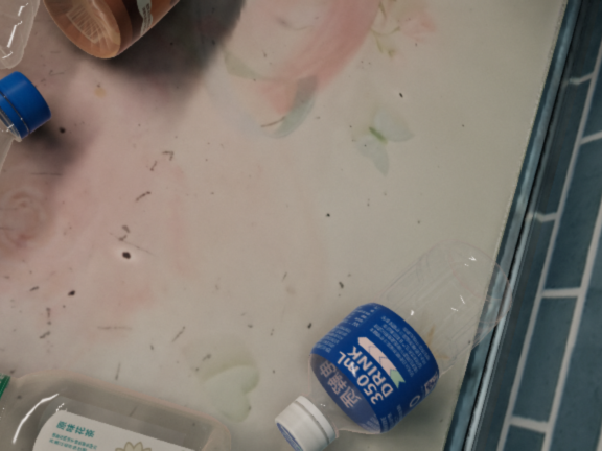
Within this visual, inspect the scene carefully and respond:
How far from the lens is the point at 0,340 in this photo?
1.073ft

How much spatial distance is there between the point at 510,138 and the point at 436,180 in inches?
2.94

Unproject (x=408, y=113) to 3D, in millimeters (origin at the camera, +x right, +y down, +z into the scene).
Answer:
(75, -79, 441)

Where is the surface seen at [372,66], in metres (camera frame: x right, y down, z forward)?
(0.050, -0.111, 0.436)

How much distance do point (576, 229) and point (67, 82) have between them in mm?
353

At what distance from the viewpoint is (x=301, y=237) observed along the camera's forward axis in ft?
1.309

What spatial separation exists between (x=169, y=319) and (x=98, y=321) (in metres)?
0.040

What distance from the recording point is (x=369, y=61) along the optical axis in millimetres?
436

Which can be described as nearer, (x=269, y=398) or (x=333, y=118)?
(x=269, y=398)

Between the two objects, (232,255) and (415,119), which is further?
(415,119)

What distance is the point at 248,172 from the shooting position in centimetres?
39.2

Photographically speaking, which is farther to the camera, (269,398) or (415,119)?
(415,119)

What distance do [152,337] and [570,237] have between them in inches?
11.70

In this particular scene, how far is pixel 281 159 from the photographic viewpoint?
1.317ft

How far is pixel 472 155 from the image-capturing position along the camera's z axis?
1.497 ft

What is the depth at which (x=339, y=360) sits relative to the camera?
340 mm

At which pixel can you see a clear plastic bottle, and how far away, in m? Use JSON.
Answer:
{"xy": [422, 343], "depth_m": 0.347}

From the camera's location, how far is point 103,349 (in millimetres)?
346
